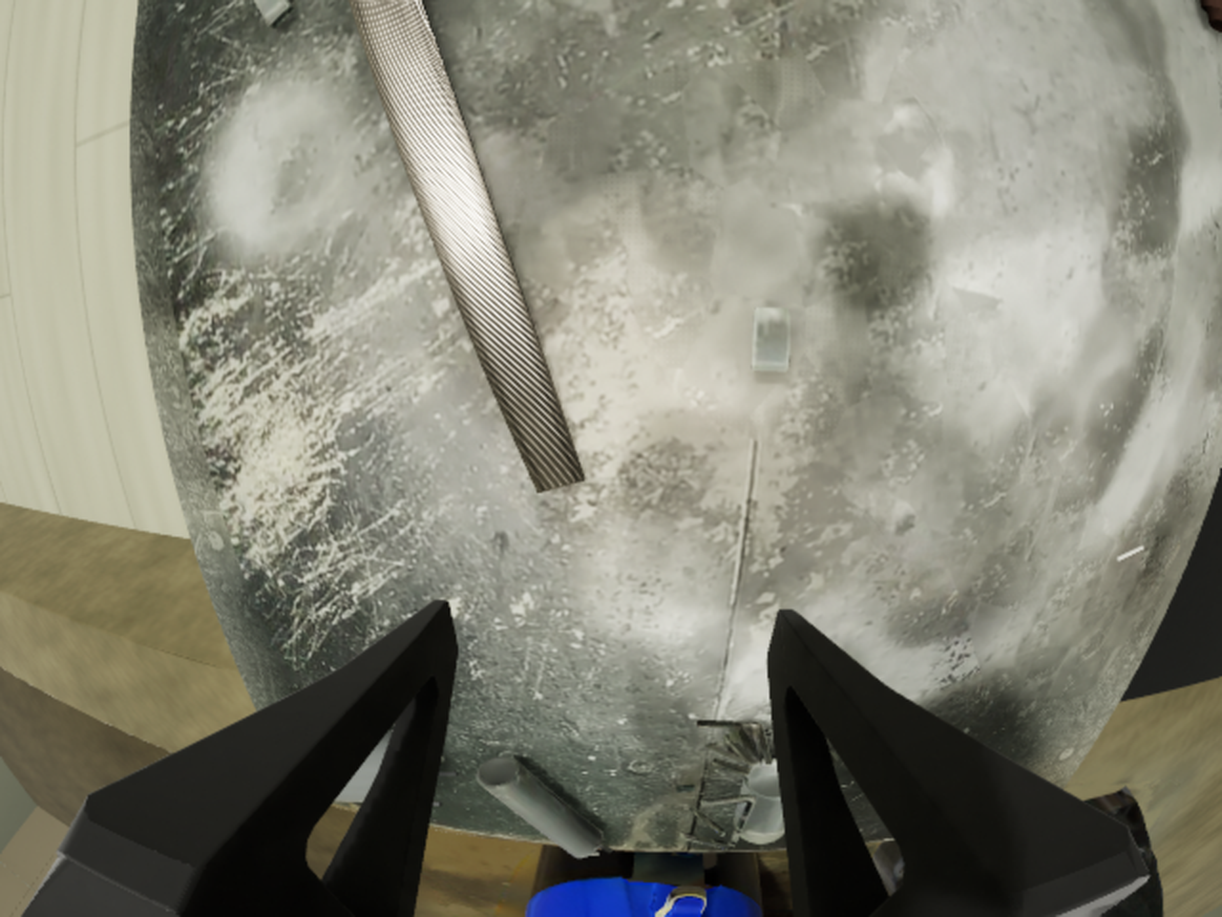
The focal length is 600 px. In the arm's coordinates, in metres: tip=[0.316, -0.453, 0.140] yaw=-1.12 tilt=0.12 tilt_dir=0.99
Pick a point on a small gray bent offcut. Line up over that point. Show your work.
Small gray bent offcut: at (778, 325)
Spot straight below the gripper: (635, 450)
Error right in the picture ≈ 0.042 m
Error up in the picture ≈ 0.044 m
Picture right, in the arm's axes = (cos(yaw), sin(yaw)) = (cos(-1.12), sin(-1.12)) = (0.436, -0.900)
Picture up, in the arm's axes = (-sin(yaw), cos(yaw)) = (0.900, 0.436)
Move = error right * picture right + error up * picture up = 0.042 * (0.436, -0.900) + 0.044 * (0.900, 0.436) = (0.058, -0.019) m
Target = tip + move = (0.316, -0.453) + (0.058, -0.019) = (0.374, -0.472) m
Length of the move = sqrt(0.058^2 + (-0.019)^2) = 0.061 m
Lined up to begin with (within 0.02 m)? 0.061 >= 0.02, so no
